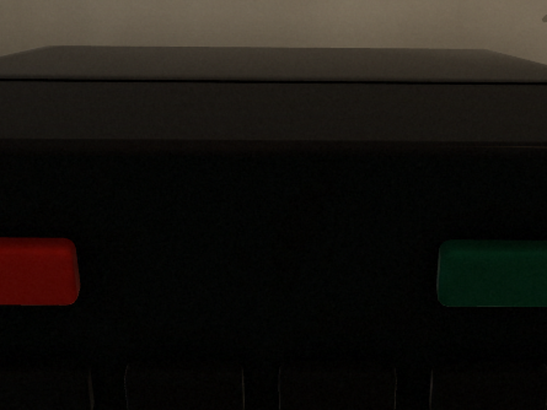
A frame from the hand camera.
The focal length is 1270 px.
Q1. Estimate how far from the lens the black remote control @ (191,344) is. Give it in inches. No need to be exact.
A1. approx. 3 inches

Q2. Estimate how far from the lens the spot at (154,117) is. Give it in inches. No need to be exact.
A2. approx. 3 inches

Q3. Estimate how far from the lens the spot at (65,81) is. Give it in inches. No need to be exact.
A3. approx. 3 inches

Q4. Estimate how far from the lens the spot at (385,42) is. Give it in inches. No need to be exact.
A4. approx. 5 inches

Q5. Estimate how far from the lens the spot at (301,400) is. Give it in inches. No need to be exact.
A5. approx. 3 inches

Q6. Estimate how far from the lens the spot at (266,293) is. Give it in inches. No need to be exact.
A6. approx. 3 inches

